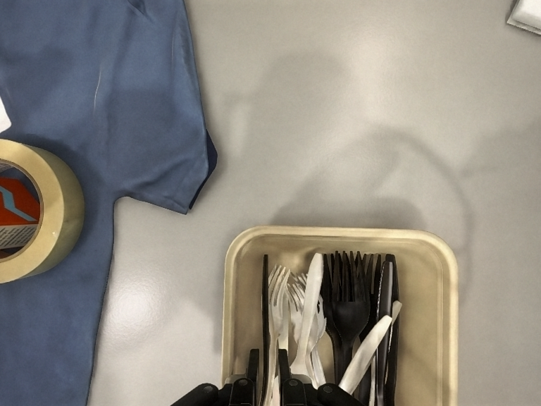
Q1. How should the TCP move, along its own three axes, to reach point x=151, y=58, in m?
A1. 0.10 m left, 0.24 m up and 0.03 m forward

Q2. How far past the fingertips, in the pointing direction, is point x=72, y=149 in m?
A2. 0.03 m

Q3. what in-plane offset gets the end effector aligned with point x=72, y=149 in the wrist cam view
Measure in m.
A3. 0.17 m left and 0.16 m up

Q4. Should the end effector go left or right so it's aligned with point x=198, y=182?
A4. left

